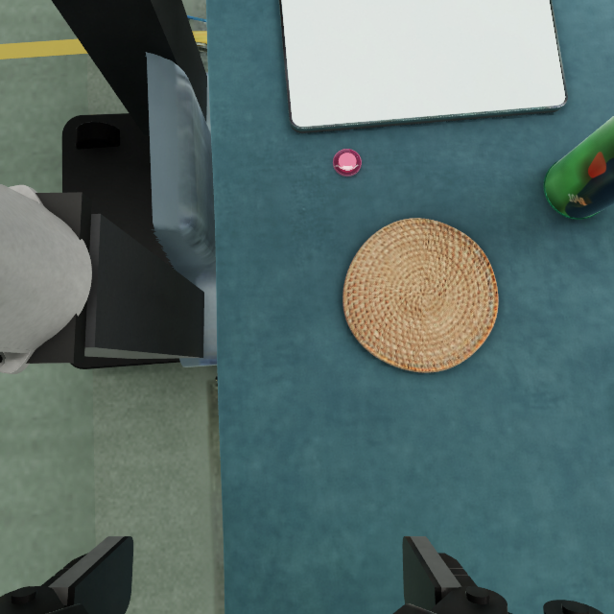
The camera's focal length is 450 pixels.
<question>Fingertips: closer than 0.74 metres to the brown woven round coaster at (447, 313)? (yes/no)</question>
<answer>Yes</answer>
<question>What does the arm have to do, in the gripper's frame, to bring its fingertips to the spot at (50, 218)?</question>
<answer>0.233 metres left; 0.206 metres up; 0.260 metres forward</answer>
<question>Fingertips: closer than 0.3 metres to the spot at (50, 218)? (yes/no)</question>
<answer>No</answer>
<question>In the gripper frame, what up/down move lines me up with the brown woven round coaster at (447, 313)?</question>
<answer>0.118 metres up</answer>
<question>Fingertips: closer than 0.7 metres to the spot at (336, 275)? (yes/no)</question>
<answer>Yes</answer>
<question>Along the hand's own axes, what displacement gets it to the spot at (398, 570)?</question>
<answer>0.099 metres right; 0.127 metres down; 0.301 metres forward</answer>
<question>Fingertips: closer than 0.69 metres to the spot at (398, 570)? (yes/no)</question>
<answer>Yes</answer>
